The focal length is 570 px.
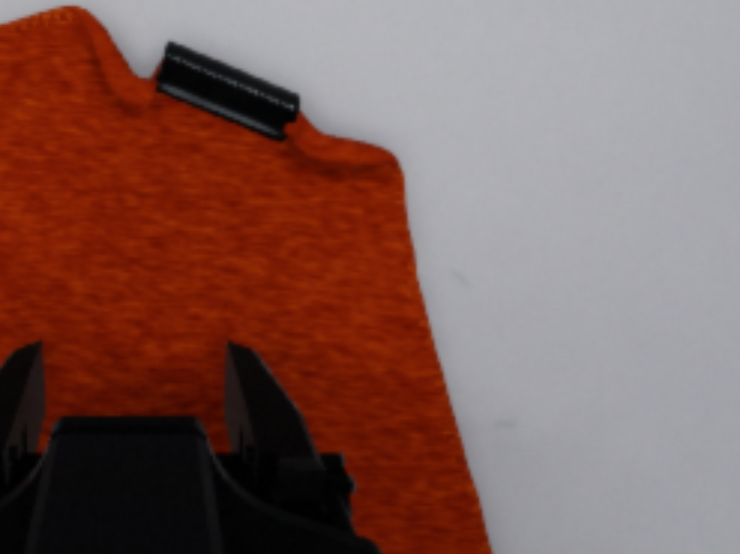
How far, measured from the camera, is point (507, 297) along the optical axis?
0.776 ft

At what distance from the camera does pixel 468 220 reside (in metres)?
0.228

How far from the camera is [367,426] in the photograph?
0.723ft

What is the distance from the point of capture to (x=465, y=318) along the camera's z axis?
0.761ft

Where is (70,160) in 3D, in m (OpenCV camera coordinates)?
(-0.099, -0.038, 0.169)

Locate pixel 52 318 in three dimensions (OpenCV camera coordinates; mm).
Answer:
(-106, 16, 174)

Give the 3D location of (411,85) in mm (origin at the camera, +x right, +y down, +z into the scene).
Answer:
(10, -68, 214)

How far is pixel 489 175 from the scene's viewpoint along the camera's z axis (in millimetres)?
229

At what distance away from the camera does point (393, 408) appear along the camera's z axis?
223 mm

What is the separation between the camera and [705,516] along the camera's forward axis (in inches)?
10.74

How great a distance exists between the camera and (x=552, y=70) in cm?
23.2

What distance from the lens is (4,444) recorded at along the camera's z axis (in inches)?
4.48
